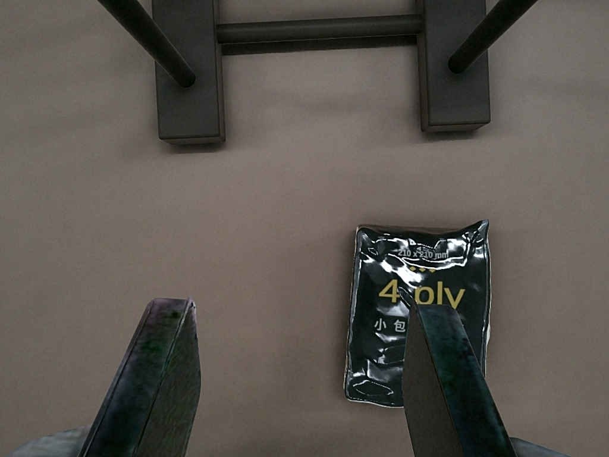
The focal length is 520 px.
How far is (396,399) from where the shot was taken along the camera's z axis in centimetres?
20.3

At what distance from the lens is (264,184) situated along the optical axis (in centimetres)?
22.6

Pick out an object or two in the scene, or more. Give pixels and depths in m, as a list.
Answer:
- black cup rack [197, 36]: 0.208 m

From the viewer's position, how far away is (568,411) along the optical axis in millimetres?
226

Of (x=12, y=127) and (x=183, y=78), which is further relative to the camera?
(x=12, y=127)

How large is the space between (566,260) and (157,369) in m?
0.204

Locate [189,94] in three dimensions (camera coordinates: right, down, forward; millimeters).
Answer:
(-46, -53, 209)

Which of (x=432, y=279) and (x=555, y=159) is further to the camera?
(x=555, y=159)

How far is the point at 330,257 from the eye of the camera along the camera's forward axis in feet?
0.743

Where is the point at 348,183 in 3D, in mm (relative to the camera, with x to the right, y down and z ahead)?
(19, -19, 226)

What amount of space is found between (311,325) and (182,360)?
0.486 feet

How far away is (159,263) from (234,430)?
0.080m

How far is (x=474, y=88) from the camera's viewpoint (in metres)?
0.207

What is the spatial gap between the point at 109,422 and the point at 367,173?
17.7 cm

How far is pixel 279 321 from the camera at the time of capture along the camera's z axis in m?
0.227

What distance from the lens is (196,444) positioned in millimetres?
228

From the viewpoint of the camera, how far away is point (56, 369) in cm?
22.9
